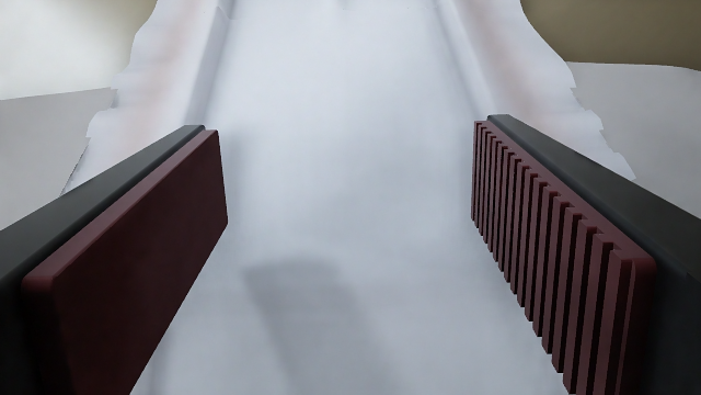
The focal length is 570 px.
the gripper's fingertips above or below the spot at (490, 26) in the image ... Below.
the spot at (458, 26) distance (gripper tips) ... 62 mm.
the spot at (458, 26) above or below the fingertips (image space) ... Above.
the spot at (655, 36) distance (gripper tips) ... 108 mm.
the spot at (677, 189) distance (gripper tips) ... 82 mm.
